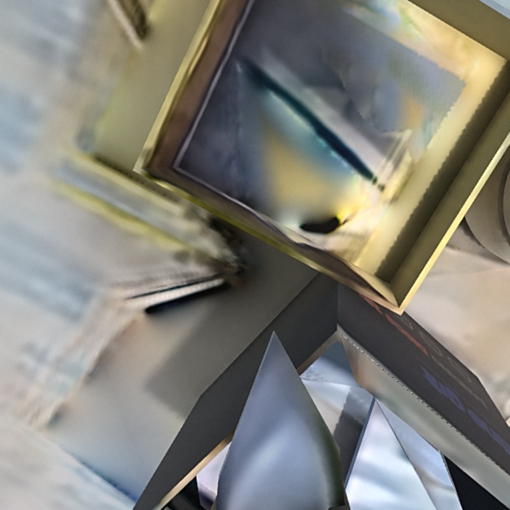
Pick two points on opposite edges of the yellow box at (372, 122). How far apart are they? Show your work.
True size ~ 13.9 cm
Opposite edges: (202, 17), (481, 189)
Apparent size = sqrt((481 - 202)**2 + (189 - 17)**2) = 328 px
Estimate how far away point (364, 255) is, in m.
0.23
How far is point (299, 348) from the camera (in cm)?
16.3
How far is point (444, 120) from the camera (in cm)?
21.7
